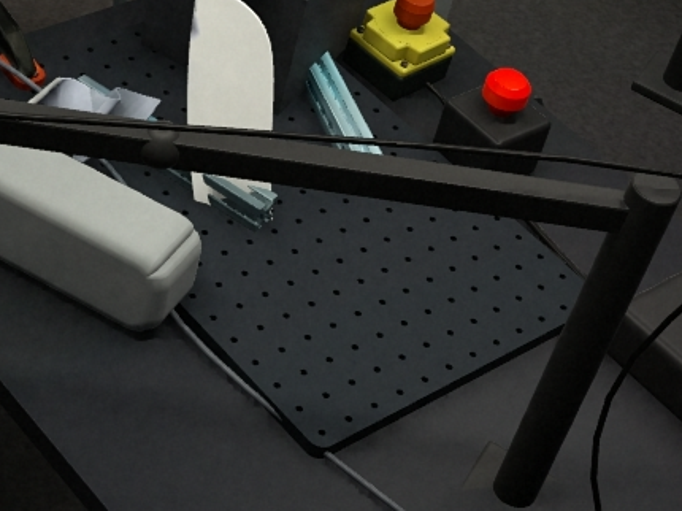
- Grasp planning: width of the emergency stop button at 379,51, in m? Tell me briefly.
- About 0.09 m across.
- Is it the light grey rounded block at 75,210 or the emergency stop button at 379,51 that's closer to the camera? Tell me briefly.
- Closer: the light grey rounded block
